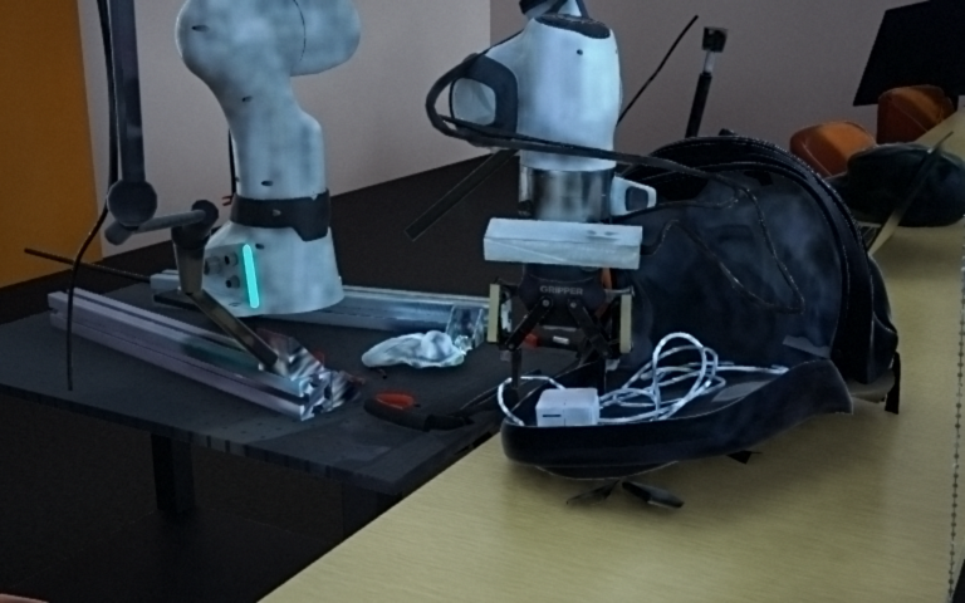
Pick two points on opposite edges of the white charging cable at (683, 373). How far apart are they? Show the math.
Actual span ≈ 6.2 cm
Edge pixels: (669, 335), (692, 398)
Apparent span = √((692 - 669)² + (398 - 335)²) = 67 px
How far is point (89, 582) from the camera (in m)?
1.603
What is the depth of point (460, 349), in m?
1.382
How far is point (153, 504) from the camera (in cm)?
271.0
